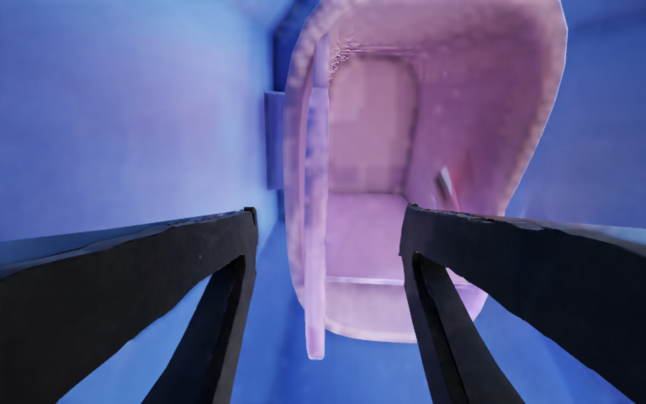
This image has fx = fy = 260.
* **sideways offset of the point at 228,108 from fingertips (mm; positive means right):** -60
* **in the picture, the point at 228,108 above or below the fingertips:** above
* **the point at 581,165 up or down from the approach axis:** down
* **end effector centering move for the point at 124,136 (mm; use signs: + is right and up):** (-68, 20)
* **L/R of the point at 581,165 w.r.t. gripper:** right
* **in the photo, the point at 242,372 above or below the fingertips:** below
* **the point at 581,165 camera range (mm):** 186
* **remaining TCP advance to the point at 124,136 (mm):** 26
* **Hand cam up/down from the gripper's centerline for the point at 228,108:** up
